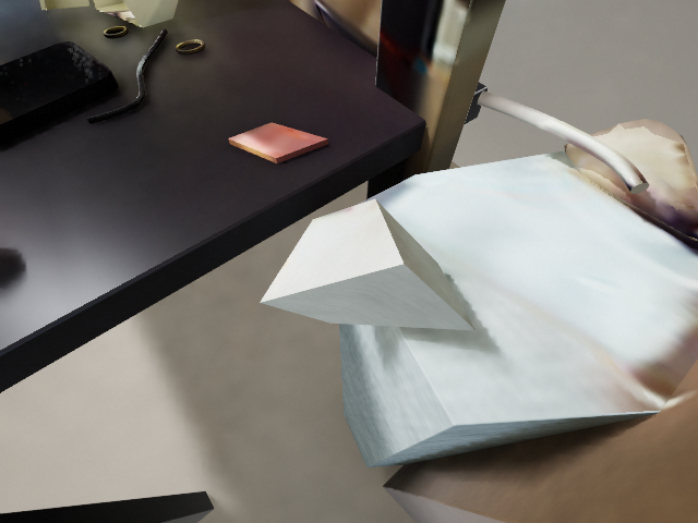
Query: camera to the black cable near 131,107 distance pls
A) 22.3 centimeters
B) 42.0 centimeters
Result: A)
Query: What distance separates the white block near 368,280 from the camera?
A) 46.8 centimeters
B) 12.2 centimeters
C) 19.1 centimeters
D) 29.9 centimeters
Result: B)
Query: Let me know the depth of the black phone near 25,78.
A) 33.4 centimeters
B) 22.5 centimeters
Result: B)
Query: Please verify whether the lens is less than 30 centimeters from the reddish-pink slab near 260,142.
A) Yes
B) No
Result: A)
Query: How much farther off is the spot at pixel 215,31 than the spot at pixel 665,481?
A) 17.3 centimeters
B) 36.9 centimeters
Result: A)
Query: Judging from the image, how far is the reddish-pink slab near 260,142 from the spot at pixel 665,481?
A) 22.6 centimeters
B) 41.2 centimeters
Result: A)
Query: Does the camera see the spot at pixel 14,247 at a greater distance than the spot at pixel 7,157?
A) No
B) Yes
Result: A)
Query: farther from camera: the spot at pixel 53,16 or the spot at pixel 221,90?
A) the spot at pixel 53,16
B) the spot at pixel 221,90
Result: A)
